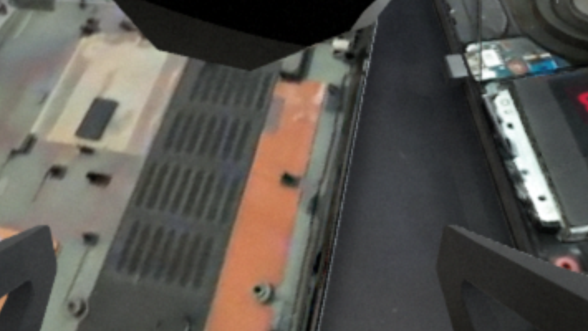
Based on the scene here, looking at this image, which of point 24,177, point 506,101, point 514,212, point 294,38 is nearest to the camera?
point 294,38

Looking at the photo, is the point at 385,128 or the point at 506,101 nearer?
the point at 506,101

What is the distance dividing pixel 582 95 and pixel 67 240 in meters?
0.234

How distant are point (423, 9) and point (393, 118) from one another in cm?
7.9

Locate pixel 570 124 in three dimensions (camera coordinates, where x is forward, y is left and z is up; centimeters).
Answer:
(21.5, -11.0, 1.7)

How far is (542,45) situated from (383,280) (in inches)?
5.24

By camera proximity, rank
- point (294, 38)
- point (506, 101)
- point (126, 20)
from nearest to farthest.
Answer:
1. point (294, 38)
2. point (506, 101)
3. point (126, 20)

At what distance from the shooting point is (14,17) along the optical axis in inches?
12.19

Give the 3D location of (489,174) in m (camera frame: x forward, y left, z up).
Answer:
(0.235, -0.086, -0.004)

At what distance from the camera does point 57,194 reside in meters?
0.244

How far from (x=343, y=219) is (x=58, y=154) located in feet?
0.491

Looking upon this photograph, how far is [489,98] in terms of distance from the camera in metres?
0.229

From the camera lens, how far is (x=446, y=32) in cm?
26.5

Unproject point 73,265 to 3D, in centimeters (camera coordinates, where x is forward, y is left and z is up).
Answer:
(22.5, 10.0, -4.6)

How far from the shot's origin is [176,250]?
224mm

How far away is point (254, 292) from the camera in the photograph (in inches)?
8.37

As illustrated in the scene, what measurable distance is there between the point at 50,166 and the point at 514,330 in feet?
0.727

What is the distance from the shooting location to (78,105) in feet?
0.886

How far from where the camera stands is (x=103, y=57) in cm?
28.5

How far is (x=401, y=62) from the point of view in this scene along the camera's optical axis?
0.275 meters

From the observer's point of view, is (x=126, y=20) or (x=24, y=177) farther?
(x=126, y=20)

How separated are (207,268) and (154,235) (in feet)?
0.100

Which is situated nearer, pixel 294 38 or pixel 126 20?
pixel 294 38
